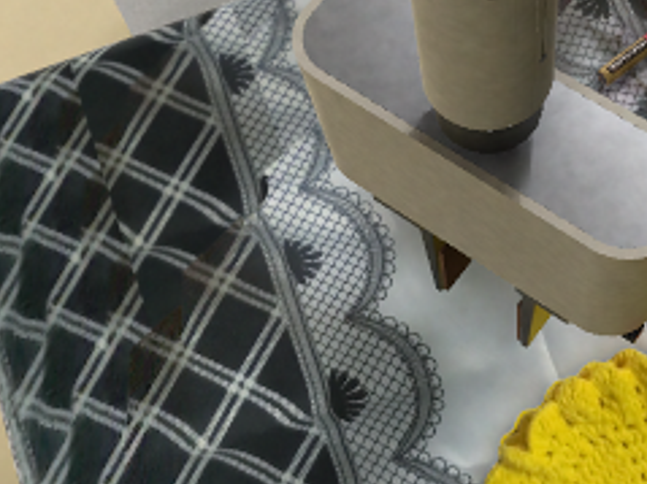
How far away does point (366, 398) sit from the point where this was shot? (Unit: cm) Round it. 80 cm
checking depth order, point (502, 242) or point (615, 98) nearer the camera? Point (502, 242)
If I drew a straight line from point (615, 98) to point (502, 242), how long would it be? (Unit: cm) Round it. 45 cm
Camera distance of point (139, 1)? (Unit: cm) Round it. 135 cm
